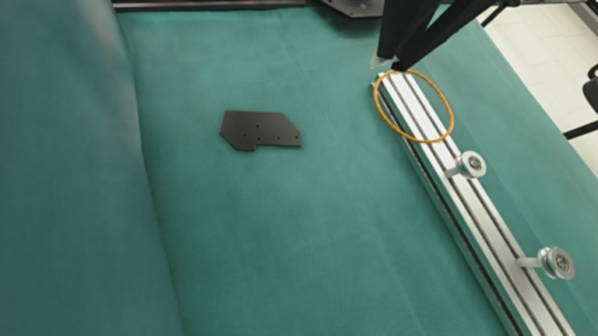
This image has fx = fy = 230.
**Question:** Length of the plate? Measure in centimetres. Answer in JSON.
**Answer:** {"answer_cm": 10.0}

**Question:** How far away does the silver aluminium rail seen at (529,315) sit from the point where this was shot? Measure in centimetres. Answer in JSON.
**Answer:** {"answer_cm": 26.8}

